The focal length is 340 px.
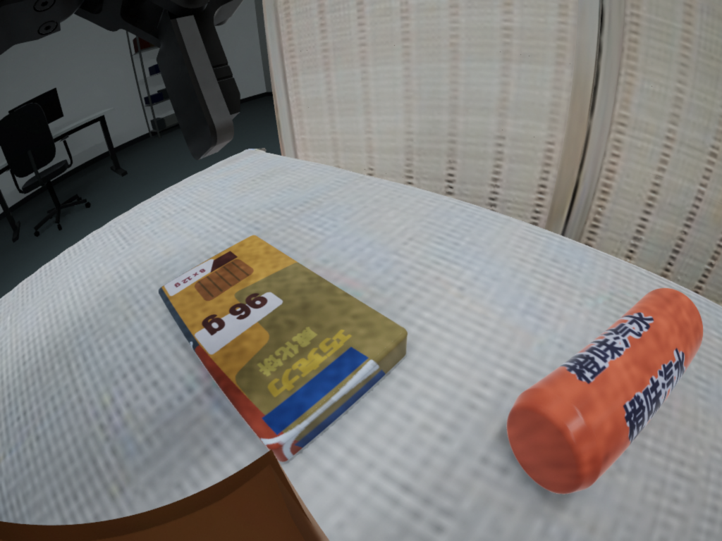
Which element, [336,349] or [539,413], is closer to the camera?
[539,413]

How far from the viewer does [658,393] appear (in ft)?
0.340

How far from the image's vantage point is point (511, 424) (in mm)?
129

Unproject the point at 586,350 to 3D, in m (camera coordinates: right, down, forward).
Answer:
(0.105, 0.037, 0.131)

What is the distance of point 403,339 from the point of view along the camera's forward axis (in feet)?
0.584

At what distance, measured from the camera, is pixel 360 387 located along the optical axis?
0.164 metres

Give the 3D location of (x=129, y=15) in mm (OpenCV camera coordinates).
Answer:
(-70, -77, 65)

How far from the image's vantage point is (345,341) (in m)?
0.175

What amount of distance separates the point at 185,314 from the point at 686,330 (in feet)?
0.968

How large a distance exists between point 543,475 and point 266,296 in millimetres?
181

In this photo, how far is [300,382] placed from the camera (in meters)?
0.156

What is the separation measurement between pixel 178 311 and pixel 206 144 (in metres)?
0.157

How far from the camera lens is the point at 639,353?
0.113 meters

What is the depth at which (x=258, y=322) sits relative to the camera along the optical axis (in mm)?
189

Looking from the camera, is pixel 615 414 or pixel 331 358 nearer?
pixel 615 414

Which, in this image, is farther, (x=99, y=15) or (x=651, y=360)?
(x=651, y=360)

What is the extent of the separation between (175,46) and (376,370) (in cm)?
16.1
